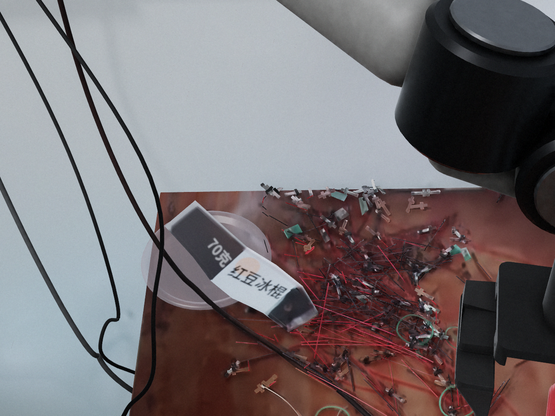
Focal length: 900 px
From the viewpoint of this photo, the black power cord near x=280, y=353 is 84.3 cm away.
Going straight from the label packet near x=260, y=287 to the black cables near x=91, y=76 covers 25.9 cm.
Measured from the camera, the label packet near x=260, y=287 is 88.1 cm away.
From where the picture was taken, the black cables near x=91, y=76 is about 79.1 cm away.
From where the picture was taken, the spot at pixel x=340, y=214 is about 95.8 cm away.
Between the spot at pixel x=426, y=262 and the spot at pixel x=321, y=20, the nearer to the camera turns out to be the spot at pixel x=321, y=20.
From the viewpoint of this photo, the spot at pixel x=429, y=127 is 38.2 cm away.
